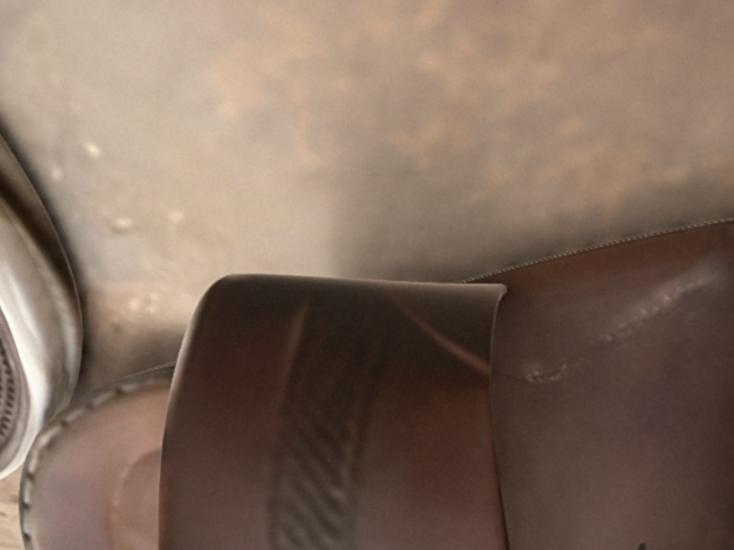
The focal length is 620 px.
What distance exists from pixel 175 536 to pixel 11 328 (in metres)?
0.096

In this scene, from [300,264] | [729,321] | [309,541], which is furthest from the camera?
[300,264]

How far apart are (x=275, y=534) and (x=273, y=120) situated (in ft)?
0.297

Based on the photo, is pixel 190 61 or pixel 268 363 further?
pixel 190 61

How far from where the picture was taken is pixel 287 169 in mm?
153

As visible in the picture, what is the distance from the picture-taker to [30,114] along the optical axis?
0.149 metres

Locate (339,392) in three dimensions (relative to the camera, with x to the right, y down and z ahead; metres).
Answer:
(-0.005, 0.019, 0.102)

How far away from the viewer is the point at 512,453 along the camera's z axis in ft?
0.498

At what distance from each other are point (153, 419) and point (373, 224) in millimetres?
87

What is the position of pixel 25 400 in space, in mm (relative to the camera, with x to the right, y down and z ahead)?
(-102, 38, 187)

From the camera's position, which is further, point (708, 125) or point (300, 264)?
point (300, 264)

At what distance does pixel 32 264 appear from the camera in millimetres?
163

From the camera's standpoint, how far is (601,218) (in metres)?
0.155

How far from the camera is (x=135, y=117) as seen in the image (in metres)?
0.147

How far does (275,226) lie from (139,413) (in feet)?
0.231

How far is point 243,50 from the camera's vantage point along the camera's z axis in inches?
5.28

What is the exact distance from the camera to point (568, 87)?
134 mm

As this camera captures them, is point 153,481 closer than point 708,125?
No

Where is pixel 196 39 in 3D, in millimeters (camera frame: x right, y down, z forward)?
(-36, -51, 133)

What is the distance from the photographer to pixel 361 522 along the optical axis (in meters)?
0.094

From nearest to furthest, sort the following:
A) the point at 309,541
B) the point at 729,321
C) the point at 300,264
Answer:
the point at 309,541 → the point at 729,321 → the point at 300,264
